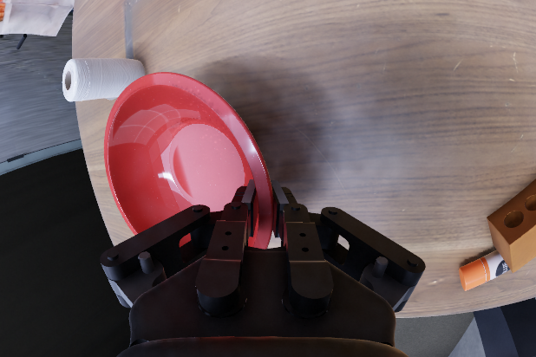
the white roll relative to gripper	Left 17.4 centimeters, then up 9.0 centimeters, then forward 9.0 centimeters
